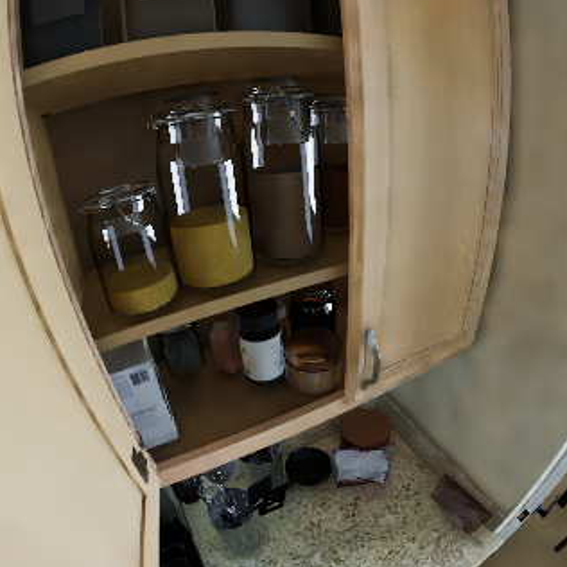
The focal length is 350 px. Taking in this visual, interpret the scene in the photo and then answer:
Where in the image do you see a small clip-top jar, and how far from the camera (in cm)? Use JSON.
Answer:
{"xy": [135, 219], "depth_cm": 36.2}

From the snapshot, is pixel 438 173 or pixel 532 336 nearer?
pixel 438 173

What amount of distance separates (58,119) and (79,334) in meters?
0.402

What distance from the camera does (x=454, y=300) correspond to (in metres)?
0.614

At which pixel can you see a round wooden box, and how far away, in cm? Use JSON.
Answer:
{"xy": [322, 354], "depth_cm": 59.3}

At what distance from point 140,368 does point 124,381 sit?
1.22 inches

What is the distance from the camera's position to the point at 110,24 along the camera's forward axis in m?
0.443

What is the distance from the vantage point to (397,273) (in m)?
0.513

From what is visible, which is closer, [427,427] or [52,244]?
[52,244]

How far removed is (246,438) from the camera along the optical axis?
1.704 feet

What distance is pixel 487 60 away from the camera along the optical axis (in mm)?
431

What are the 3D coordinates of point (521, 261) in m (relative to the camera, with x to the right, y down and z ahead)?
(0.459, -0.062, 0.580)

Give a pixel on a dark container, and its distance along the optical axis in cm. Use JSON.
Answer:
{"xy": [69, 29], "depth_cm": 26.6}

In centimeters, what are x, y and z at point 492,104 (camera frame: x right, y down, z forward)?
(34.0, -31.4, 47.1)

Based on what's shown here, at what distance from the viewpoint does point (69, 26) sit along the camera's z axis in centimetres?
26.4

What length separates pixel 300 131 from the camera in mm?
431

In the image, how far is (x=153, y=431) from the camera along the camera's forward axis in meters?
0.501

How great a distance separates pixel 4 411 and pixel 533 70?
821 mm

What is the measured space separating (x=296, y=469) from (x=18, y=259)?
1.003 m

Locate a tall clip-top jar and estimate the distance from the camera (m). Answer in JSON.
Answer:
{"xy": [223, 226], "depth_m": 0.415}

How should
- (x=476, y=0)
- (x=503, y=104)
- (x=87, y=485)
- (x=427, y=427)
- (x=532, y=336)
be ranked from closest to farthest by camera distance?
(x=87, y=485) → (x=476, y=0) → (x=503, y=104) → (x=532, y=336) → (x=427, y=427)
